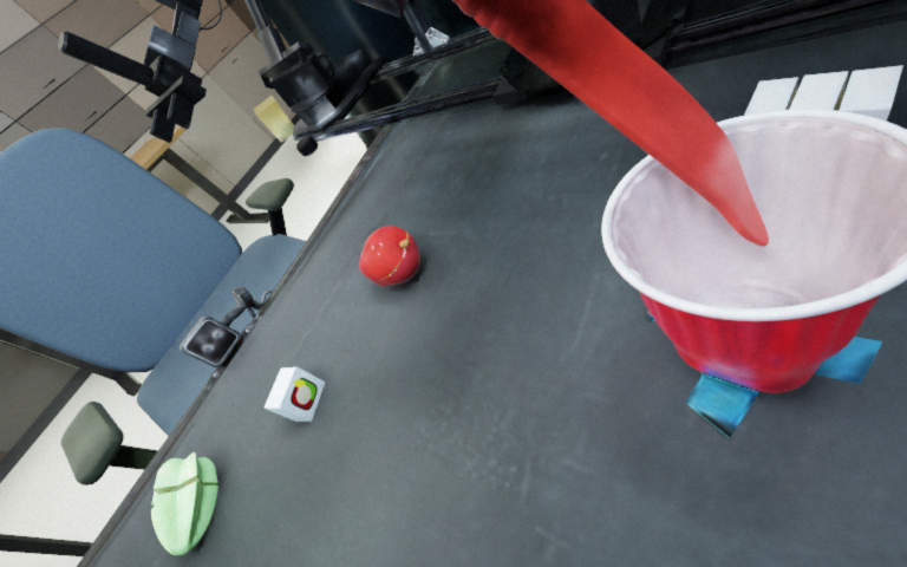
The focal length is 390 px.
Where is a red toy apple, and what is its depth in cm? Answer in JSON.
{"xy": [384, 264], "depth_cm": 35.3}
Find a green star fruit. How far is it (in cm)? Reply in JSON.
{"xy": [181, 522], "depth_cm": 31.9}
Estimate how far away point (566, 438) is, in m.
0.234
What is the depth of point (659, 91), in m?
0.137
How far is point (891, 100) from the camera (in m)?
0.215
